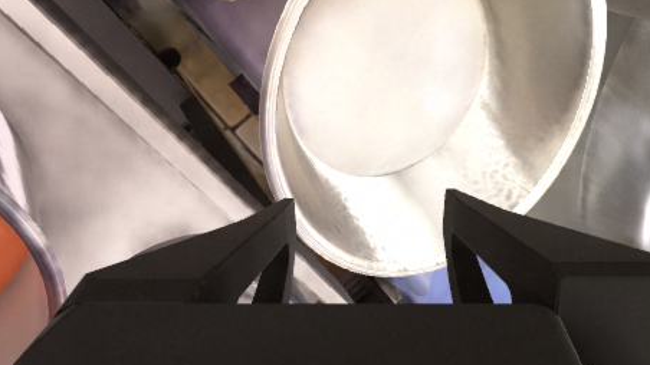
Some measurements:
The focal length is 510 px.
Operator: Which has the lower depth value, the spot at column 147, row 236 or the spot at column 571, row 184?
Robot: Going with the spot at column 147, row 236.
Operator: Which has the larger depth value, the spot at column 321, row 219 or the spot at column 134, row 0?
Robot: It would be the spot at column 134, row 0.
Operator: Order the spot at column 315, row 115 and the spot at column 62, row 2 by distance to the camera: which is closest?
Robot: The spot at column 315, row 115, it seems.
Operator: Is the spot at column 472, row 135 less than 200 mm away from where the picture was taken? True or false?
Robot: False
